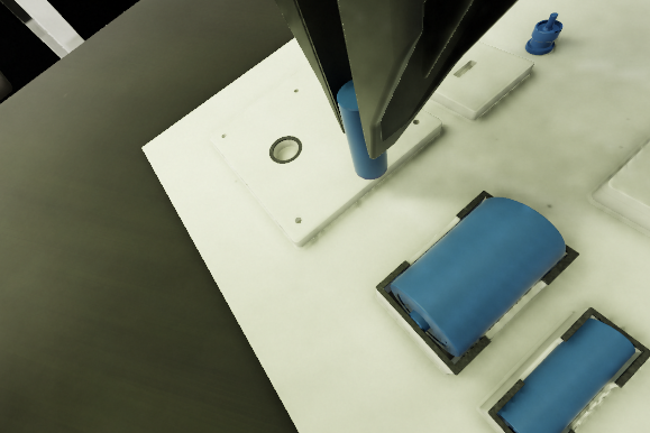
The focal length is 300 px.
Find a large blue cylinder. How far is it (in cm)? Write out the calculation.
Position in the image: (527, 246)
Opposite edges: (419, 326), (537, 212)
Span in pixels = √((537 - 419)² + (326 - 212)²) = 164 px
Physical span ≈ 6.1 cm
Distance = focal length · physical span / span in pixels = 300 · 6.1 / 164 = 11.2 cm
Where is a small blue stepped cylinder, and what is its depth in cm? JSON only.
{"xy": [540, 43], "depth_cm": 18.1}
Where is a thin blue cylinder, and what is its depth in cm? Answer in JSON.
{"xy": [532, 420], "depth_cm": 9.7}
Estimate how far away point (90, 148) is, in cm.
27.6
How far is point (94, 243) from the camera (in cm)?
21.6
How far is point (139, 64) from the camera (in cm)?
33.1
